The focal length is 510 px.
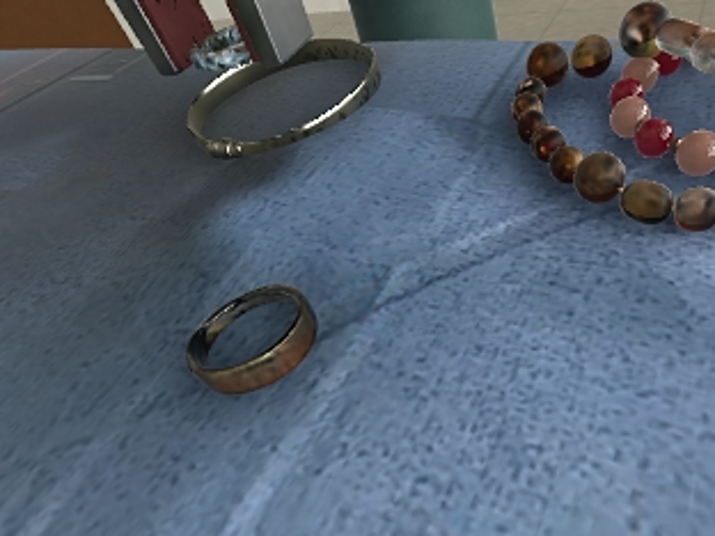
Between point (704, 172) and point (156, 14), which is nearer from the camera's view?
point (704, 172)

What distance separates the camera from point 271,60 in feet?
0.420

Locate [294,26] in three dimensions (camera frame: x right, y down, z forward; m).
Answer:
(-0.012, -0.056, 0.132)

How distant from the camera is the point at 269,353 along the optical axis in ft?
0.269

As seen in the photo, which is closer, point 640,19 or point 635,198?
point 635,198

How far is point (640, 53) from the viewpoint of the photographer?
10.9 cm

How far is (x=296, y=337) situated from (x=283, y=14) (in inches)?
3.17

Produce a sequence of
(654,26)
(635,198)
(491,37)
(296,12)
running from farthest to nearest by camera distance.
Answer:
1. (491,37)
2. (296,12)
3. (654,26)
4. (635,198)

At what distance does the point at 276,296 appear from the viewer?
98 millimetres

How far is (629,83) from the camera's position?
105 millimetres

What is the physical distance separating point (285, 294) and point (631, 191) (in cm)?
6.3

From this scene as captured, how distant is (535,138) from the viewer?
0.342 ft

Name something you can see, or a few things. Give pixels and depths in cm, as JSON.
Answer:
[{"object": "stone set ring", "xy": [221, 40], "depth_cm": 14.7}, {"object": "metal ring", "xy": [294, 337], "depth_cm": 8.4}, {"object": "thin metal bangle", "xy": [331, 117], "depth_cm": 14.1}]

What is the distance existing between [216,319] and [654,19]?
0.358ft

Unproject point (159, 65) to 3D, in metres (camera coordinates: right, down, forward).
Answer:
(-0.045, -0.048, 0.143)

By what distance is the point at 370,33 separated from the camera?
561 mm

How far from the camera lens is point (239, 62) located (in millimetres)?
133

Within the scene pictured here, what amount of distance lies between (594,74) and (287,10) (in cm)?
7.3
